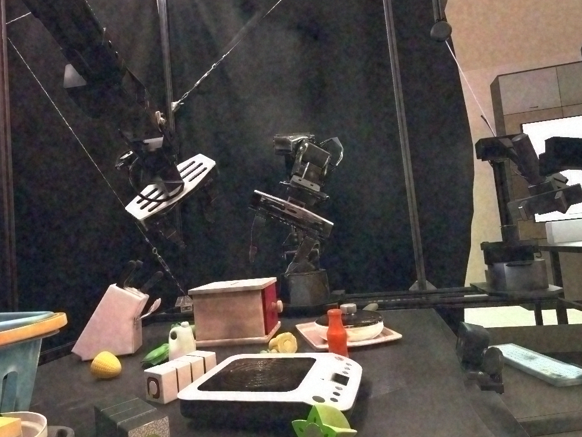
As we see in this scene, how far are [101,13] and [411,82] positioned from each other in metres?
0.89

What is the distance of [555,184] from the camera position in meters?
0.61

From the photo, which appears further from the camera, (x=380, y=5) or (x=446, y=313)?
(x=380, y=5)

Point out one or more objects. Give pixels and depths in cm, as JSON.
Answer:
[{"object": "wooden box", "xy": [237, 303], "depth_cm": 72.7}, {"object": "black pot lid", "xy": [368, 319], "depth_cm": 63.1}, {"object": "knife block", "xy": [126, 337], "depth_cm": 70.6}]

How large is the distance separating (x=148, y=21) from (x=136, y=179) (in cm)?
56.1

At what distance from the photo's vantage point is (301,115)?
121.5cm

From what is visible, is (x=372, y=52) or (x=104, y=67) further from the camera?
(x=372, y=52)

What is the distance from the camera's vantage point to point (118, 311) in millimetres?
709

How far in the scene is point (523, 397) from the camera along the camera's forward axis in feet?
3.15

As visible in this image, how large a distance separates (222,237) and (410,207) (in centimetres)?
58.5

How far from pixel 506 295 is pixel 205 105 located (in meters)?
1.02

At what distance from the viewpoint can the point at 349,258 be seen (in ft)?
3.89

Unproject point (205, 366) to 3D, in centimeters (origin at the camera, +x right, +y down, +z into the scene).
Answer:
(-11.6, 20.1, 52.0)

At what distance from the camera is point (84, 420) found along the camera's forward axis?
0.44 metres

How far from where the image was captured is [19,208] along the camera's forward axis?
2.379ft

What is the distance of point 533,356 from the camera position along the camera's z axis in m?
1.19

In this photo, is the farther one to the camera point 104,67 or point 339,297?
point 339,297

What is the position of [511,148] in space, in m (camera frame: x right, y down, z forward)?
(0.481, -0.153, 0.837)
